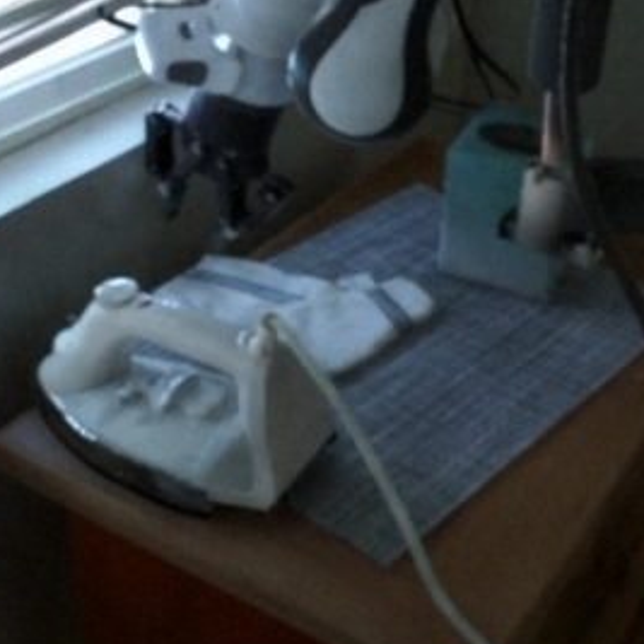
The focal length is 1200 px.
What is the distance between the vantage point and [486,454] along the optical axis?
0.918 metres

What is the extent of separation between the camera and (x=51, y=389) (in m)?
0.919

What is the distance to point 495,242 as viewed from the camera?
1.085 meters

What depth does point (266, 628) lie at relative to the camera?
904mm

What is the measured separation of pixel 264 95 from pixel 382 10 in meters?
0.176

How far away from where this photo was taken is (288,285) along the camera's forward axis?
1.096 metres

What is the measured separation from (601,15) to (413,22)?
0.371m

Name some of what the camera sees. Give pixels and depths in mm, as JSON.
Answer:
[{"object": "iron power cord", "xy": [469, 635], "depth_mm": 743}, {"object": "white clothes iron", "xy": [165, 461], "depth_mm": 854}]

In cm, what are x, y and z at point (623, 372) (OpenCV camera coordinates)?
(25.8, 4.3, 101.1)

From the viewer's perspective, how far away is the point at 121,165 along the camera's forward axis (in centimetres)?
107.3

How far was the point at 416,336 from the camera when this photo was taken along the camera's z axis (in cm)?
104.6

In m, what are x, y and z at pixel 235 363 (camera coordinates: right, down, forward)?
(-0.057, 0.027, 0.812)

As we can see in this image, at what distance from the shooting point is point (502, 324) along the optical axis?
1065 mm
